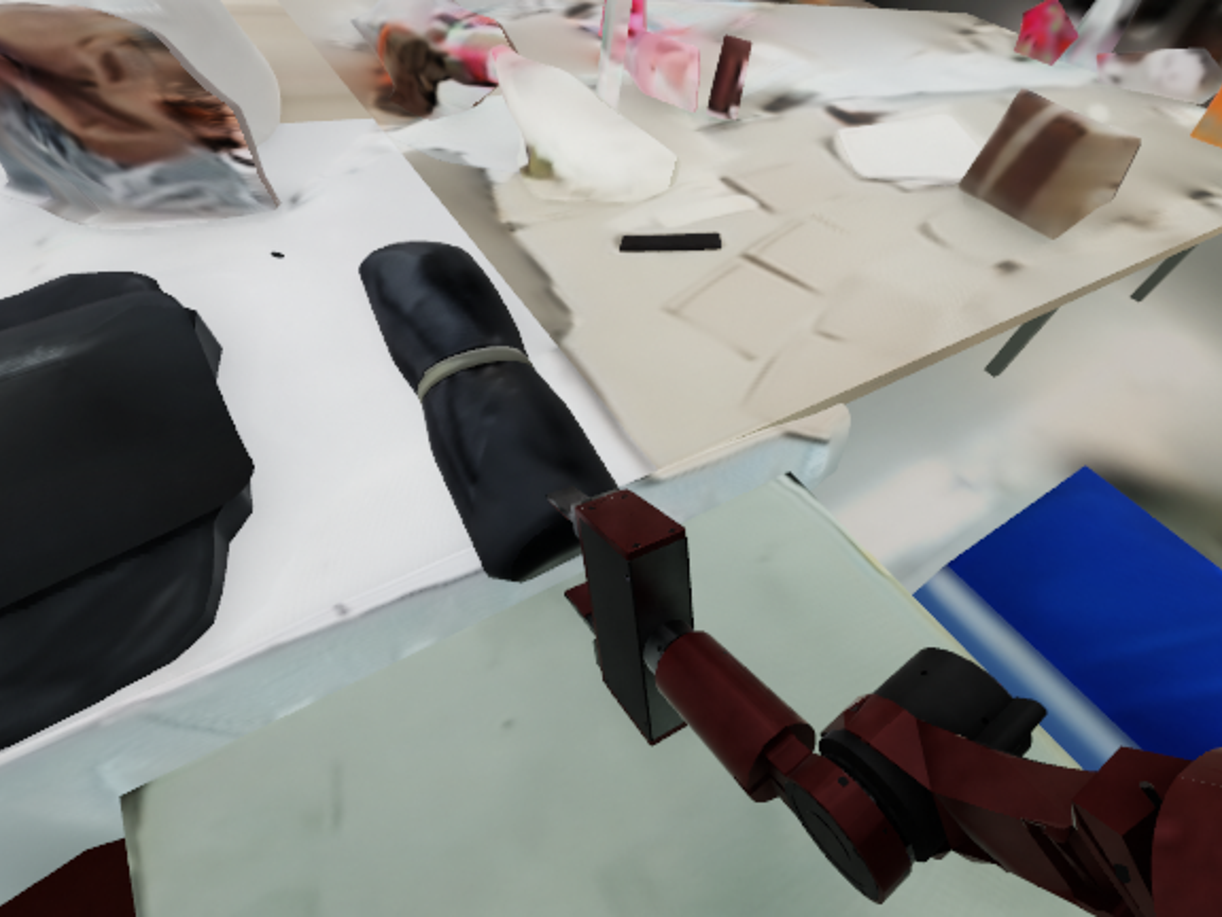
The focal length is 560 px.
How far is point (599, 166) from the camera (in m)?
1.026
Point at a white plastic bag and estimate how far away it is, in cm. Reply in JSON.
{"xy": [559, 115], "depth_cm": 98.3}
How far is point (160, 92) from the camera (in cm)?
66.9
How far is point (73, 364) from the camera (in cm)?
52.4
